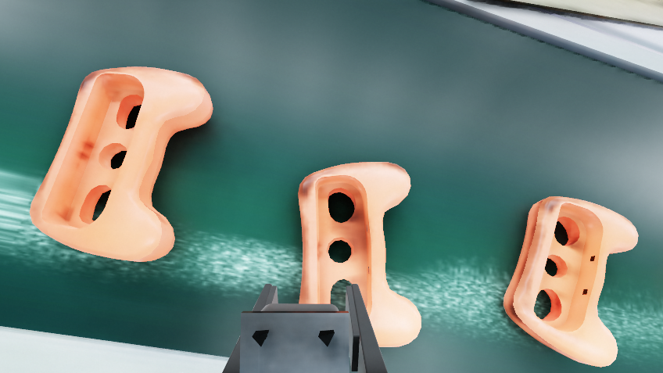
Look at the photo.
The left-right offset of the point at <386, 200> with respect to the end effector is 5.6 cm to the right.
In the wrist camera image, the vertical offset of the point at <229, 32> from the gripper's pointing line is 18.0 cm up.
Seen from the wrist camera, the point at <229, 32> is offset from the fingertips by 7.9 cm to the left.
Projected onto the approach axis, the distance from the fingertips to the point at <229, 32> comes to 15.6 cm.
